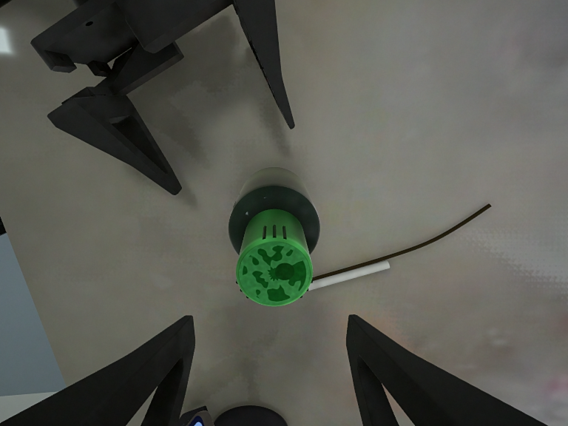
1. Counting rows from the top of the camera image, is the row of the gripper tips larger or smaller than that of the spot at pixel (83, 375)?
smaller
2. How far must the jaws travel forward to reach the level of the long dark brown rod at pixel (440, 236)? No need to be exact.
6 in
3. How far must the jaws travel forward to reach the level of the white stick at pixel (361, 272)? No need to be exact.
6 in
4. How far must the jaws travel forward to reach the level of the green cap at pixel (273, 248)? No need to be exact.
1 in
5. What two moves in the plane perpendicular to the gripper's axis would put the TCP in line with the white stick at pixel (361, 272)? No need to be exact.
right by 3 in and down by 3 in
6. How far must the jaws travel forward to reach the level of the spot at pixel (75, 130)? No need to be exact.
3 in
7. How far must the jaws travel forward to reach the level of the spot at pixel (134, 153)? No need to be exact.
4 in
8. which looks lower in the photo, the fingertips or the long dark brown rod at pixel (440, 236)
the fingertips
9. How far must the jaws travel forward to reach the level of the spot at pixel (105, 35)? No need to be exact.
4 in
